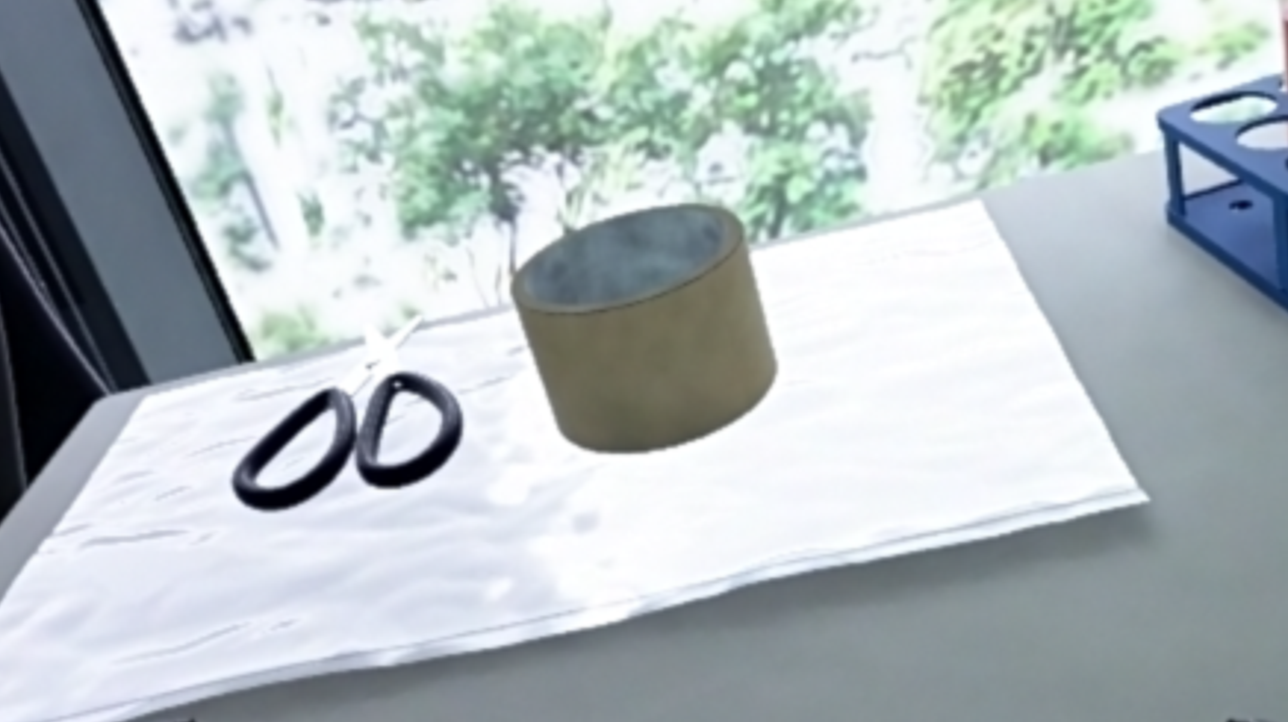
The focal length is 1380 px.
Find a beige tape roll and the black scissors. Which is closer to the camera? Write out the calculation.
Beige tape roll: at (626, 307), depth ≈ 45.9 cm
Black scissors: at (361, 375), depth ≈ 60.3 cm
Comparison: 45.9 < 60.3
Closer: beige tape roll
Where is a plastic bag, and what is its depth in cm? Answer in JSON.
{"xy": [505, 540], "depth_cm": 46.3}
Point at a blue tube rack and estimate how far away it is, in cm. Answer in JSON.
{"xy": [1268, 249], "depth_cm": 49.8}
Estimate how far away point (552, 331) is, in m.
0.473
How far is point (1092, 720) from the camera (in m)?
0.329
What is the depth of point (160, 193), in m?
1.130
